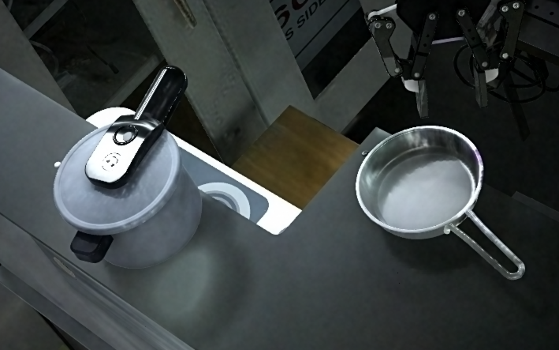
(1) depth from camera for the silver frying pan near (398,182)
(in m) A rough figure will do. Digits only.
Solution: 1.4
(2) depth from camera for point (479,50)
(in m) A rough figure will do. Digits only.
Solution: 1.3
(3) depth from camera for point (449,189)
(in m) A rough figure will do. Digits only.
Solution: 1.4
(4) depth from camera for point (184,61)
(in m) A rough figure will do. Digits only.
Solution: 2.6
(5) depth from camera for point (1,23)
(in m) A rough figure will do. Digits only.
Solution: 2.3
